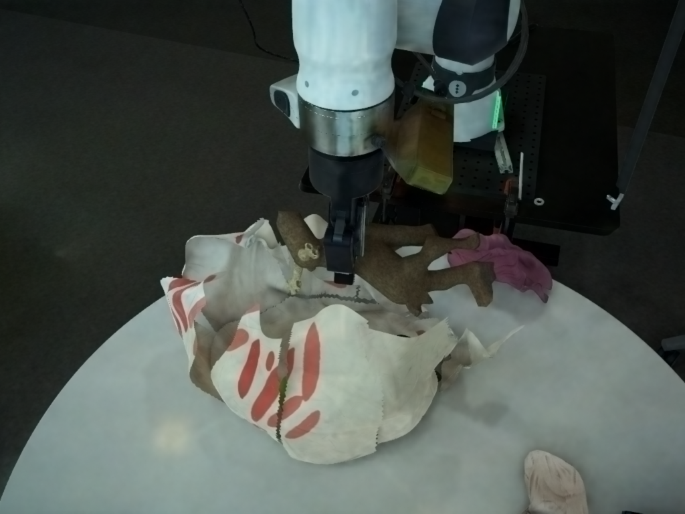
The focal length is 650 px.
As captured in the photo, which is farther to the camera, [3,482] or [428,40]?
[3,482]

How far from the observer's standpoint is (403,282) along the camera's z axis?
0.69m

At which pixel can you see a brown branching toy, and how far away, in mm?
(388, 270), 690 mm

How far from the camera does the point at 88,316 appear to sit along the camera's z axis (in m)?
2.07

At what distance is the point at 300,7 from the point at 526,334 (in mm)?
712

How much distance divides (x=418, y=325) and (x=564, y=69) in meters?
0.88

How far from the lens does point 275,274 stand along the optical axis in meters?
1.08

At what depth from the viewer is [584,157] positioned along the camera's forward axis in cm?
131.4

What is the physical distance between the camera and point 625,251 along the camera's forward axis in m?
2.21

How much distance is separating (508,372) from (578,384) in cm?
10.3

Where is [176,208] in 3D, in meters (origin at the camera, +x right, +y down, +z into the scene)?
(-0.615, -0.180, 2.431)

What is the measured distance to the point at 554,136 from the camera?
1.37m

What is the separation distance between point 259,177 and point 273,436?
5.924ft

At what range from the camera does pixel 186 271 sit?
1.03 m

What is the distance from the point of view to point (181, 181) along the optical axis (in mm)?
2542

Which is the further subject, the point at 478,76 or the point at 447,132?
the point at 478,76

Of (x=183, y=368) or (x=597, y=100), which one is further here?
(x=597, y=100)

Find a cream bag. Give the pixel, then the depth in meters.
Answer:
[372, 370], 0.784 meters

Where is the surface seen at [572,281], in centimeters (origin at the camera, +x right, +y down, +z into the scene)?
(74.5, 7.9, 212.0)
